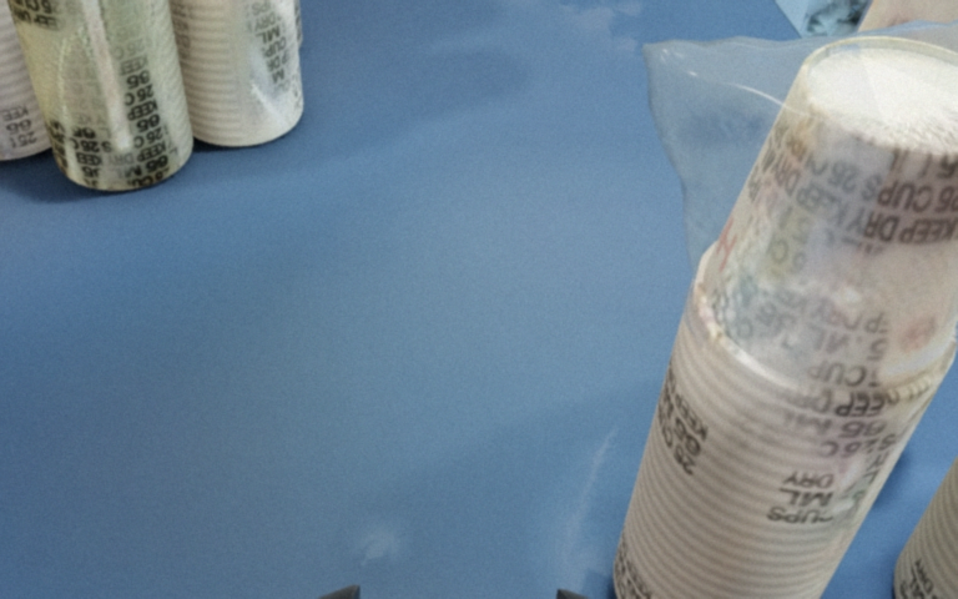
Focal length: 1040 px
**Question:** How far must I translate sideways so my jaws align with the spot at [376, 164] (centimeters)? Count right as positive.
**Answer:** -3.0

**Question:** Aligning with the spot at [487, 367]. Lateral correction? Vertical correction (centimeters)? Positive means right and down.
**Answer:** [1.3, -3.8]

**Question:** Lateral shift needed to align the end effector with the spot at [337, 29] (centimeters)? Use signs: + is right.
**Answer:** -5.3

**Question:** How deep is the spot at [337, 29] relative to the fingertips, in the gripper's pointing direction (centimeters)?
**Answer:** 29.7

